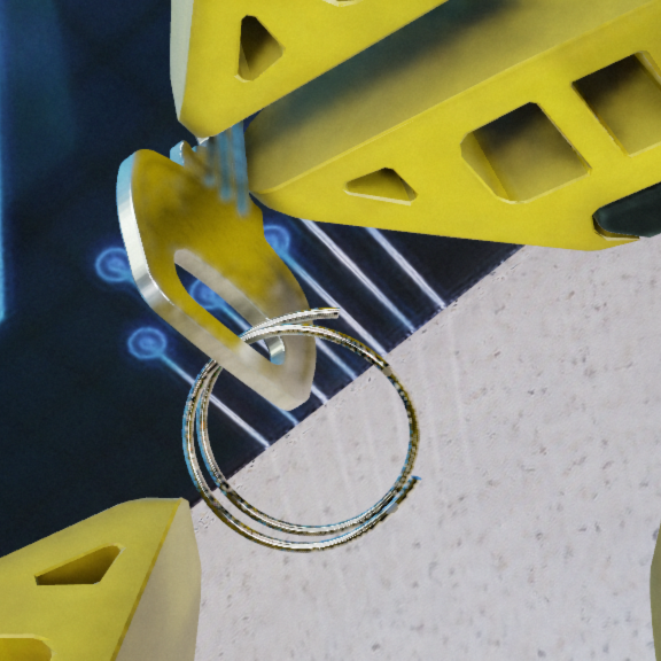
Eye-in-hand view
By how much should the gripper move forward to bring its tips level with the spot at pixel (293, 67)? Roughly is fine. Looks like 3 cm.
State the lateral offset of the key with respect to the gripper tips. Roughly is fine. Roughly 2 cm left for the key.
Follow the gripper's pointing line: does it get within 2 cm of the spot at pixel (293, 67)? Nope
